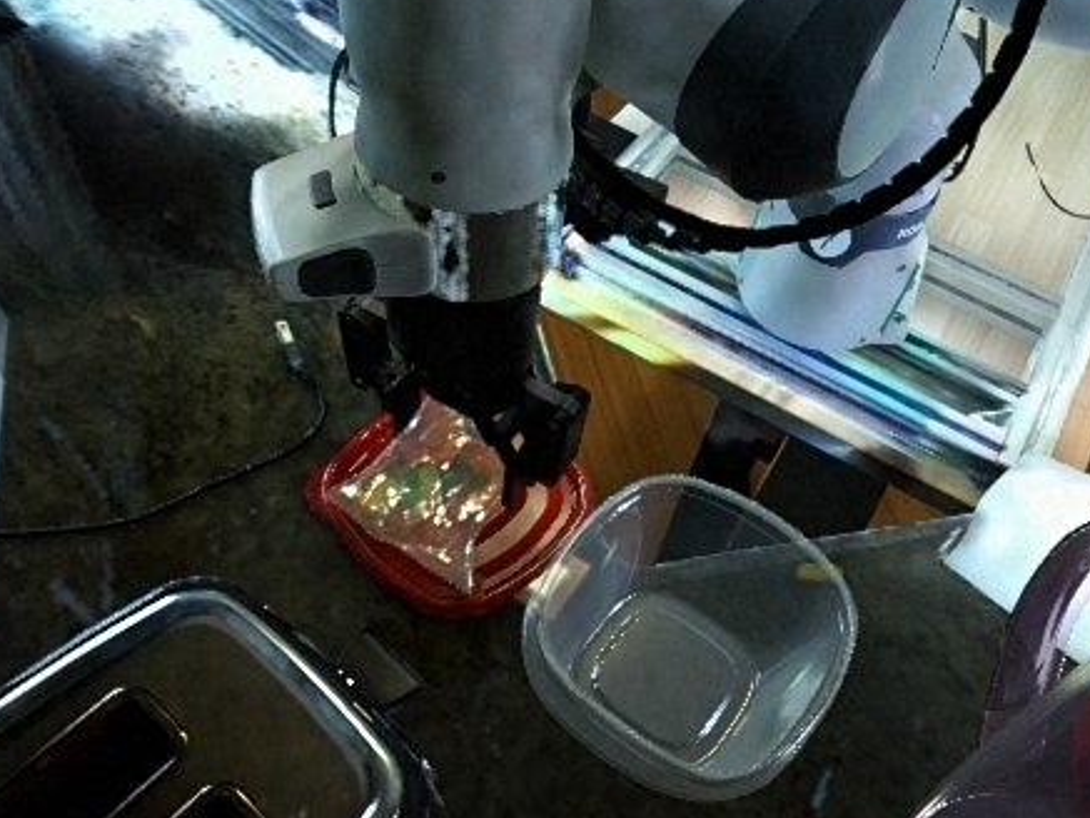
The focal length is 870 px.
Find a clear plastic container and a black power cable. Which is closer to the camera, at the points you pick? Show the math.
Clear plastic container: pixel (679, 659), depth: about 53.1 cm
Black power cable: pixel (285, 332), depth: about 61.5 cm
Depths: 53.1 < 61.5
Closer to the camera: clear plastic container
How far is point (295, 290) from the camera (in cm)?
34.9
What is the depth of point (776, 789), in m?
0.499
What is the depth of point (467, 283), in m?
0.355
